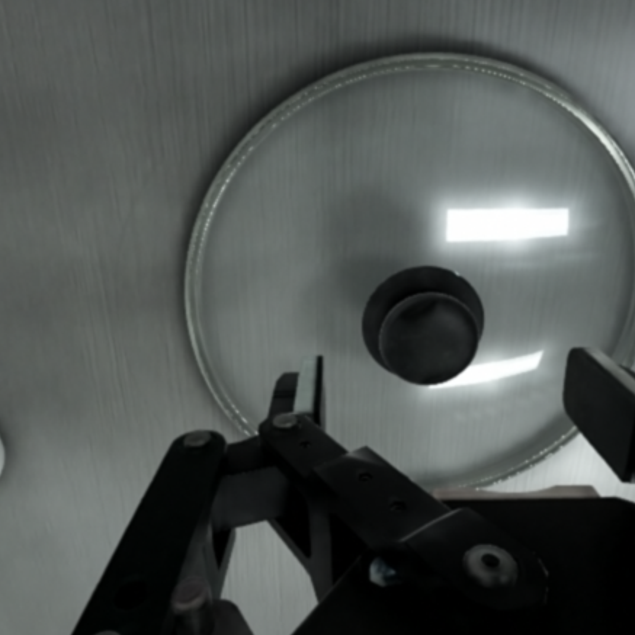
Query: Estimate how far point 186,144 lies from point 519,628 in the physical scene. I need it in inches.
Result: Best guess: 10.0 inches.
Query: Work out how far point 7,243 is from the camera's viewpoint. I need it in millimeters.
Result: About 286 millimeters.
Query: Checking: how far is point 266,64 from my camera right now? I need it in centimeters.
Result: Approximately 25.1 centimeters.
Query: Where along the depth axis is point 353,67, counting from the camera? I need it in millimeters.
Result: I'd say 240 millimeters.
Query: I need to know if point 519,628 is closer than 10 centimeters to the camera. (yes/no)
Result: yes
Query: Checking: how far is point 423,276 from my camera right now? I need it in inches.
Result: About 9.8 inches.
